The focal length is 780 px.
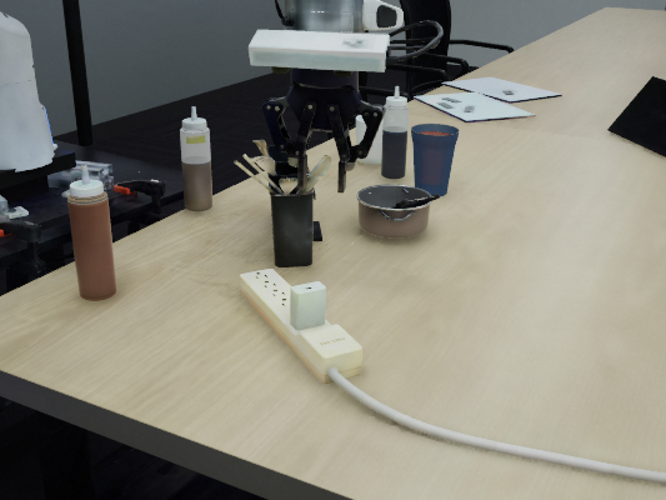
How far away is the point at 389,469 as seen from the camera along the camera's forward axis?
713 millimetres

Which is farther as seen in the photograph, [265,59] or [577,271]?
[577,271]

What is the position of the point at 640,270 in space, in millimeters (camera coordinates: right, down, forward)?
(447, 30, 1135)

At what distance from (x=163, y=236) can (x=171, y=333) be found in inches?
12.45

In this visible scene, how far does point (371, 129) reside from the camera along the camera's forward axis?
2.840 feet

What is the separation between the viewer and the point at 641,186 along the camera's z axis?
1.498 meters

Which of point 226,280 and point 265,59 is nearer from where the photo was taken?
point 265,59

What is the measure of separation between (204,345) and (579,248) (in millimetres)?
619

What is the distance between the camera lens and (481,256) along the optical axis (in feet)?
3.846

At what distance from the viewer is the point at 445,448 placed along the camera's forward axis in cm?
74.3

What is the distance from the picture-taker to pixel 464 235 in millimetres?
1250

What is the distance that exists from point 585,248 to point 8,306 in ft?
2.746

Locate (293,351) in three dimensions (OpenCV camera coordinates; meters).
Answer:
(-0.046, 0.118, 0.905)

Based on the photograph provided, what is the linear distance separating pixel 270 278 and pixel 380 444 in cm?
34.3

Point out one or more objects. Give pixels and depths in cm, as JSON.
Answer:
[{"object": "white plug", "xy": [305, 313], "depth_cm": 89.4}, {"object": "black utensil holder", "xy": [285, 225], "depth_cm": 109.7}, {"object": "white power cord", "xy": [340, 381], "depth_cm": 81.2}, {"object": "half full sauce bottle", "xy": [194, 201], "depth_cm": 132.0}, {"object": "white power strip", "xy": [336, 349], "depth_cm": 84.3}]

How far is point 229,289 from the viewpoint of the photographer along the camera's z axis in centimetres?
105.5

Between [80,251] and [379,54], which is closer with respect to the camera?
[379,54]

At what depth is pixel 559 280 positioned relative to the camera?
43.25 inches
